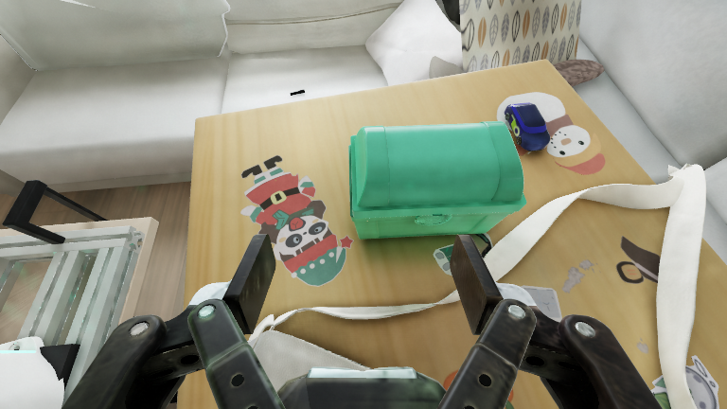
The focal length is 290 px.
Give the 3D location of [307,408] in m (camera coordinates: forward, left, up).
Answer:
(0.071, 0.014, -0.051)

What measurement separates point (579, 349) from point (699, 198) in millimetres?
336

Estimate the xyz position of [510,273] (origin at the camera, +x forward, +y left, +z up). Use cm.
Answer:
(26.8, -13.7, -6.4)

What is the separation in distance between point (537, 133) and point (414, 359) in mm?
278

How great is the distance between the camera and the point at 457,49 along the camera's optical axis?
111.2 centimetres

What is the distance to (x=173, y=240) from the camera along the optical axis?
4.312 ft

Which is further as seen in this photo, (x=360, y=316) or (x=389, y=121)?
(x=389, y=121)

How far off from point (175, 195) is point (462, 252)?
5.374 ft

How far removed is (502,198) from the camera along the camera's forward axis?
21.9cm

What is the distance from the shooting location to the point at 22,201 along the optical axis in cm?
42.1

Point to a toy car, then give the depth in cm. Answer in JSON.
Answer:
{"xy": [537, 137], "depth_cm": 32.7}

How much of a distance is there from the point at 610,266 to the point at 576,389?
0.789 feet

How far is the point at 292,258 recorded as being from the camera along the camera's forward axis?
0.905 feet

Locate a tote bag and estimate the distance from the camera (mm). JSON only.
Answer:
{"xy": [689, 215], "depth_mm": 273}

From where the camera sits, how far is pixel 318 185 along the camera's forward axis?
1.039 feet

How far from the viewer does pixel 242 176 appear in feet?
1.058

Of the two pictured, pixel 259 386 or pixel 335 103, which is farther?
pixel 335 103

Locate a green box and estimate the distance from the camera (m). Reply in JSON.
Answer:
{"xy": [408, 181], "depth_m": 0.206}

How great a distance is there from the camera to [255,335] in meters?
0.221

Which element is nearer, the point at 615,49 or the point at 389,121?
the point at 389,121
